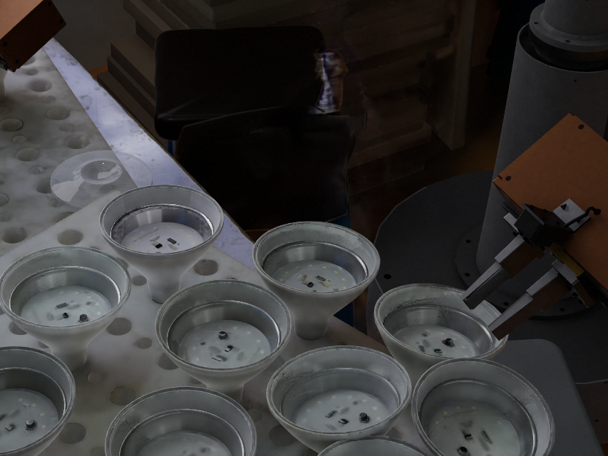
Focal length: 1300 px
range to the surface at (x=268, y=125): 2.08 m
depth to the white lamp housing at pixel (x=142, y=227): 1.28 m
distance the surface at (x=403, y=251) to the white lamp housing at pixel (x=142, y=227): 0.92 m
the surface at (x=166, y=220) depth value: 1.29 m
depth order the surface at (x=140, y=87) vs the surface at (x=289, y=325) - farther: The surface at (x=140, y=87)
